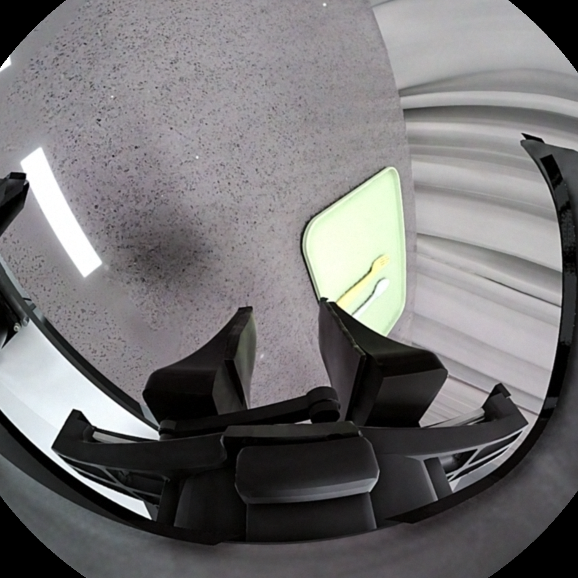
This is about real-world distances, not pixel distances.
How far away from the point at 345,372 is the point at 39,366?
0.366 m

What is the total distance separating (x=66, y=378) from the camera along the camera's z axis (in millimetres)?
220

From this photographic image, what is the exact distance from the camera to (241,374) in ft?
0.265

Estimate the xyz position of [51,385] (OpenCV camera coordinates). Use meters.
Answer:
(-0.318, 0.133, 0.204)

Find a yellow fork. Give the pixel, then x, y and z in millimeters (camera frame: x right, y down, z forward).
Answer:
[348, 299], at (95, 17, 384)

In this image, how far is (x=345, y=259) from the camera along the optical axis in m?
0.363

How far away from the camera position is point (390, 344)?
70 millimetres

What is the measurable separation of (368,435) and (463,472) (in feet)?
0.197

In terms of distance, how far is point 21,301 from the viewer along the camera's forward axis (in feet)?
0.557

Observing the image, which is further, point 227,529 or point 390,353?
point 390,353

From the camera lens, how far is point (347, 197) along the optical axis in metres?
0.304

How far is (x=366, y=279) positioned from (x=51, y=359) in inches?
19.28

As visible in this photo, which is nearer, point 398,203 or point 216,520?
point 216,520

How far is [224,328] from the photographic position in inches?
3.89

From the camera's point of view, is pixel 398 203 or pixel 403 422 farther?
pixel 398 203

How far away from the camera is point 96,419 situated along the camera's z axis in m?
0.258

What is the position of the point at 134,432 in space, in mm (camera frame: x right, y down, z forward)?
(-256, 242, 308)
